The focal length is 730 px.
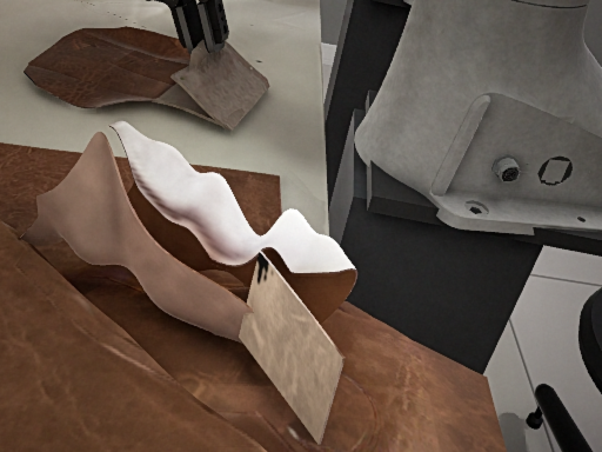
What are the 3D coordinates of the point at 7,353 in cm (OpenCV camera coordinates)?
(-11.6, 5.0, 29.1)

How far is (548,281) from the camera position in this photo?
5.755 feet

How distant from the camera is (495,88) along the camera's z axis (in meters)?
0.459

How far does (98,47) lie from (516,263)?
0.374m

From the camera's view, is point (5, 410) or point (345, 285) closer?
point (5, 410)

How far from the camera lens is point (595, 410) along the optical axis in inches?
56.28

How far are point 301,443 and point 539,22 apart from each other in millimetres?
301

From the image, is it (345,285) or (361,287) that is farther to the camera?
(361,287)

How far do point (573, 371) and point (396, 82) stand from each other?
1.185 meters

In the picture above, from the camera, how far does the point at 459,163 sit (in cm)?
48.2

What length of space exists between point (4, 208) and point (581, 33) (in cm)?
37.0

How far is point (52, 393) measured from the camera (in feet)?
0.917

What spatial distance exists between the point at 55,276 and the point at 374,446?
0.158 metres

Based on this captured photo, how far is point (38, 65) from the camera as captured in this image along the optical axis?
56.6 cm

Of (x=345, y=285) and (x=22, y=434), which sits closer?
(x=22, y=434)

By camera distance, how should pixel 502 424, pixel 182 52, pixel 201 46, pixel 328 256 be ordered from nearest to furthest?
pixel 328 256, pixel 201 46, pixel 182 52, pixel 502 424

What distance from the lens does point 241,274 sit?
0.344 meters

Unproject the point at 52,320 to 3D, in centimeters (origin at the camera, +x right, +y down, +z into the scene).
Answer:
(-10.4, 4.0, 30.9)

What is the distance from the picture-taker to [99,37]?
0.623 meters

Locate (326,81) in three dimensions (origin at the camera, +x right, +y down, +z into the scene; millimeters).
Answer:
(85, -483, 2465)

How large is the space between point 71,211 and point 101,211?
1.4cm

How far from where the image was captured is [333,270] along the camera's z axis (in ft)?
0.955

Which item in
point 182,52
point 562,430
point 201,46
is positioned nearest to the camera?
point 201,46
